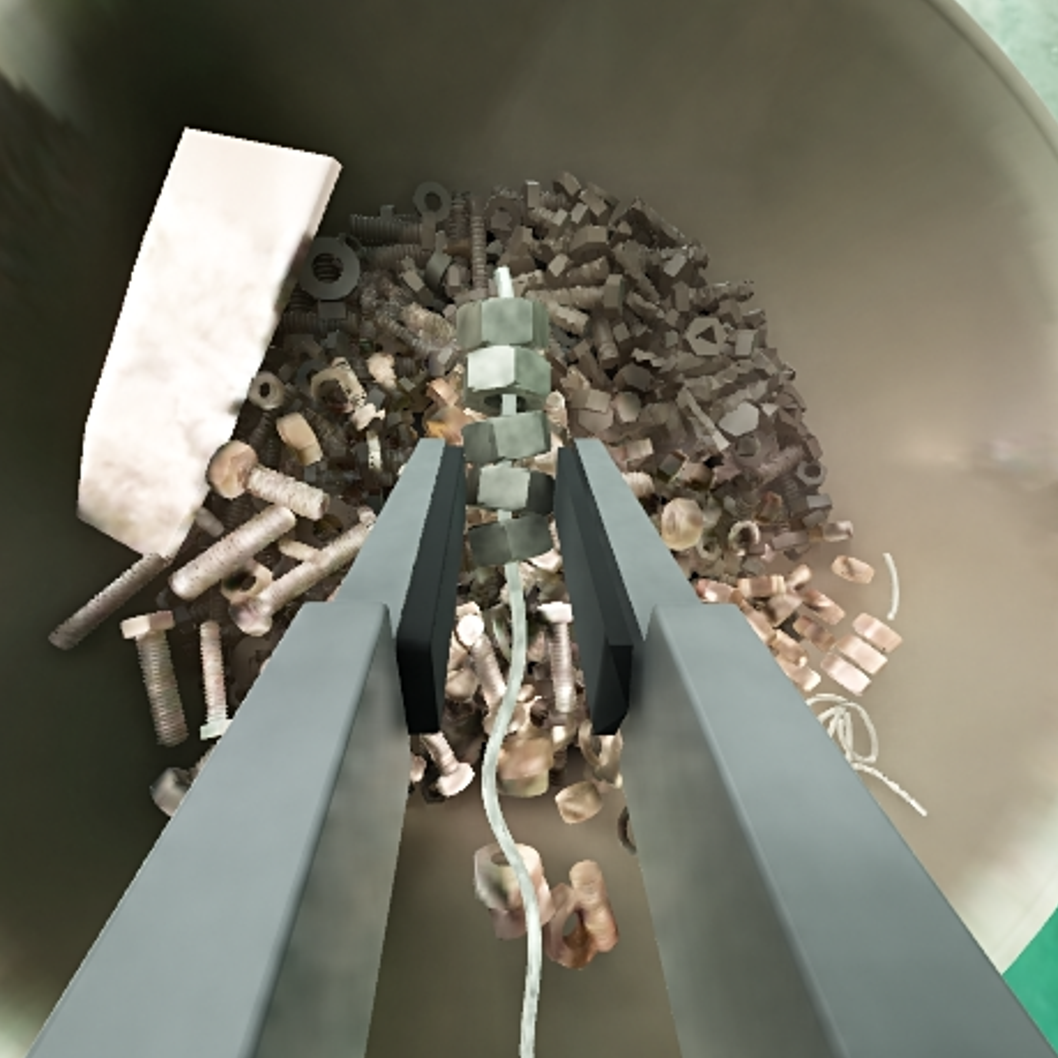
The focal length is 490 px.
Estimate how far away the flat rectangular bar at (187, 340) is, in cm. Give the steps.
True size: about 12.4 cm
Endpoints: (112, 536), (264, 143)
Apparent size = sqrt((264 - 112)^2 + (536 - 143)^2) = 421 px
Distance = focal length * true size / apparent size = 490 * 12.4 / 421 = 14.4 cm
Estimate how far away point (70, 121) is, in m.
0.127
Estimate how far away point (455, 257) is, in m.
0.188
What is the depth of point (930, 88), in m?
0.144
